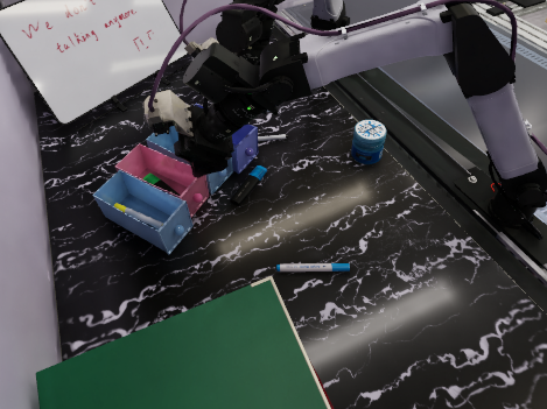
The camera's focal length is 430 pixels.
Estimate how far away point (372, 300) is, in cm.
69.3
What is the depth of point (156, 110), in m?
0.606
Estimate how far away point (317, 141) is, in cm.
96.4
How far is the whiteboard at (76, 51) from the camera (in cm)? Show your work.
Actual span: about 41.7 cm
Opposite edges: (28, 78), (164, 3)
Apparent span = sqrt((164 - 28)^2 + (78 - 3)^2) = 155 px
Distance = focal length * actual span / apparent span = 430 * 41.7 / 155 = 115.7 cm
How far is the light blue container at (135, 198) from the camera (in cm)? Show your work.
Actual span: about 18.6 cm
Opposite edges: (104, 184), (186, 233)
Apparent span = sqrt((186 - 104)^2 + (233 - 184)^2) = 96 px
Distance = focal length * actual span / apparent span = 430 * 18.6 / 96 = 83.3 cm
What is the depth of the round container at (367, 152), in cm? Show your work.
Actual span: about 6.2 cm
Opposite edges: (351, 150), (382, 154)
Apparent span = sqrt((382 - 351)^2 + (154 - 150)^2) = 31 px
Distance = focal length * actual span / apparent span = 430 * 6.2 / 31 = 86.0 cm
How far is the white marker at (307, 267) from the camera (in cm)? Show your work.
Actual span: about 9.3 cm
Opposite edges: (276, 267), (332, 267)
Apparent span = 332 - 276 = 56 px
Distance = focal length * actual span / apparent span = 430 * 9.3 / 56 = 71.4 cm
